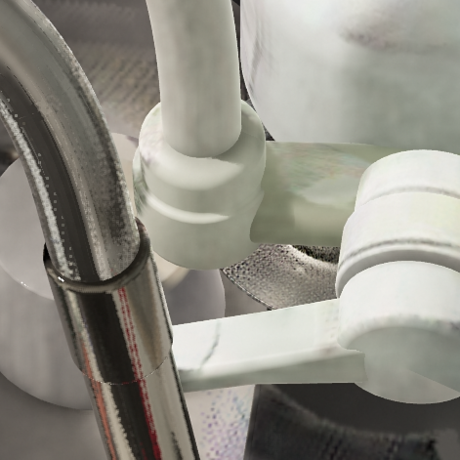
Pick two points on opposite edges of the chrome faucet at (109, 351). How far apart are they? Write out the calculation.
Actual size ≈ 1.8 cm
Edges: (74, 361), (173, 335)
Size in pixels = √((173 − 74)² + (361 − 335)²) = 102 px
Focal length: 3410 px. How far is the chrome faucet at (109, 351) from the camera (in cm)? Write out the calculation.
Distance = focal length × actual size / size in pixels = 3410 × 1.8 / 102 = 60.2 cm
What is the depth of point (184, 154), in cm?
81.3
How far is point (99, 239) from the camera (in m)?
0.574
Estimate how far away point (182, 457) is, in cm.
63.1
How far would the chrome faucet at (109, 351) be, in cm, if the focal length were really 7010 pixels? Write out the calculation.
Distance = focal length × actual size / size in pixels = 7010 × 1.8 / 102 = 123.7 cm
